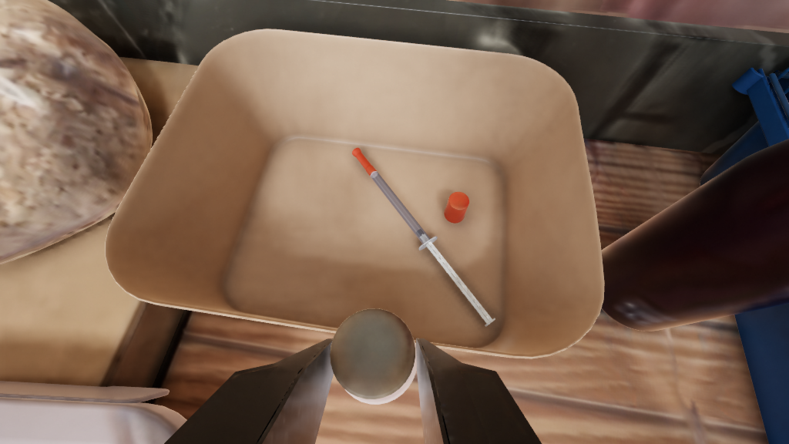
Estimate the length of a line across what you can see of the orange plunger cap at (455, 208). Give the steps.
Real span ≈ 2.8 cm
Edge pixels: (451, 222), (462, 191)
Apparent span = √((462 - 451)² + (222 - 191)²) = 33 px
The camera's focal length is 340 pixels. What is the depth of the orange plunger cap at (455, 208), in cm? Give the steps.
Depth = focal length · real span / apparent span = 340 · 2.8 / 33 = 28.8 cm
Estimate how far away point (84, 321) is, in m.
0.210
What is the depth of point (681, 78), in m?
0.258
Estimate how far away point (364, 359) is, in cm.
7.7
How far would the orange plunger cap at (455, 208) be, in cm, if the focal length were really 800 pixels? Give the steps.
Depth = focal length · real span / apparent span = 800 · 2.8 / 33 = 67.9 cm
